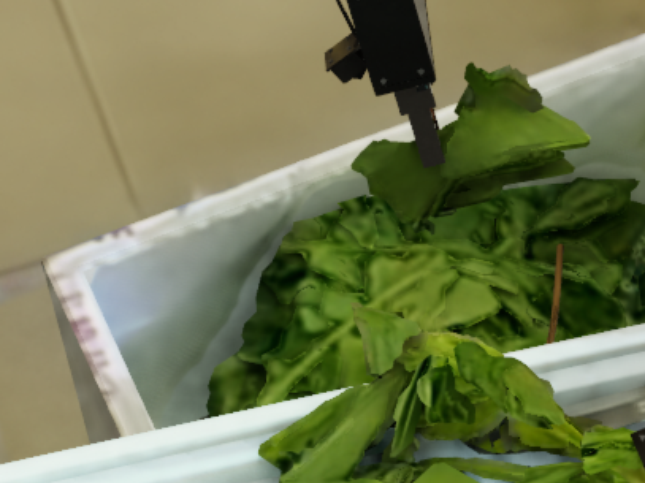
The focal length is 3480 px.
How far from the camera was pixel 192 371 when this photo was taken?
299.7cm

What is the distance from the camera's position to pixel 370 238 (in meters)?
2.895

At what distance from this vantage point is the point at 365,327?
204.6 cm

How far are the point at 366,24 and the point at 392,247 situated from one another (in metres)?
0.552

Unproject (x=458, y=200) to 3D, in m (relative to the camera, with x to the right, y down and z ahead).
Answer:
(0.099, -0.030, 2.533)

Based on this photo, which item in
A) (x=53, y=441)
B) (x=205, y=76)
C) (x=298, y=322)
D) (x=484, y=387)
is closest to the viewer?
(x=484, y=387)

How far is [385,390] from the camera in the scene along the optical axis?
80.58 inches

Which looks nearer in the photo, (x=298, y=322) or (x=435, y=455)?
(x=435, y=455)

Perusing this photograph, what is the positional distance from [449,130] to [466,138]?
0.054ft

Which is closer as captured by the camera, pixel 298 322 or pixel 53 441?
pixel 298 322

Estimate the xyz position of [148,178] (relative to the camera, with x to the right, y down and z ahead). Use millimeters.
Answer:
(-162, -59, 3229)

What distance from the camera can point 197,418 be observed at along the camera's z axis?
10.014 feet

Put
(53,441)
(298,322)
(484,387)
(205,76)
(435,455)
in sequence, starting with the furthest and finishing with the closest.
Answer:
(205,76) > (53,441) > (298,322) > (435,455) > (484,387)

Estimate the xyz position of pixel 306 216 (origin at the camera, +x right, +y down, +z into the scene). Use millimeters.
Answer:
(-13, -21, 2899)

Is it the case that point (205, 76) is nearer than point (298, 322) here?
No

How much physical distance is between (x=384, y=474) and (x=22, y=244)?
120.3 cm

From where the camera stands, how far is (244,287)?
2938 millimetres

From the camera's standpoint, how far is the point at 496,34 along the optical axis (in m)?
3.309

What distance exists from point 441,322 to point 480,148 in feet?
1.268

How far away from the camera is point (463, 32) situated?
10.863 feet

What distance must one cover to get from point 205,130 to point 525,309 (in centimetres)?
45.5

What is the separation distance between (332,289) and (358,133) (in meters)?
0.403

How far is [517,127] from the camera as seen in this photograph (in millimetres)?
2497
